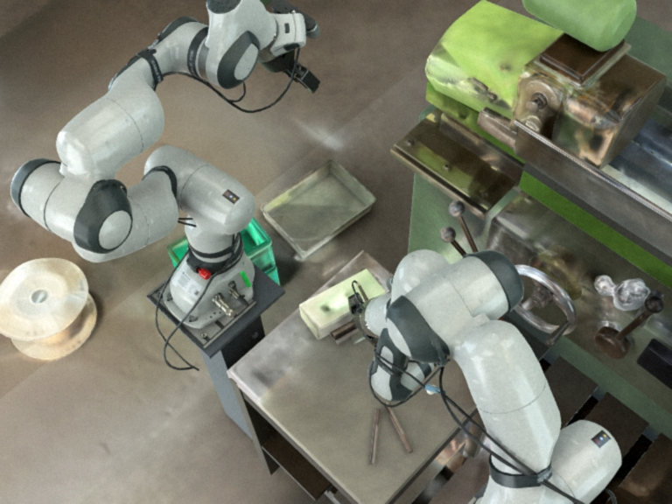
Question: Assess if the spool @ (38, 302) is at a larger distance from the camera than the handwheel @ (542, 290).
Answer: yes

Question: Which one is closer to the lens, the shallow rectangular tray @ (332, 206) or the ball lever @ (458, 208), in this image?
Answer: ball lever

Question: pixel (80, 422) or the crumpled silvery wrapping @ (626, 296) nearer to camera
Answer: crumpled silvery wrapping @ (626, 296)

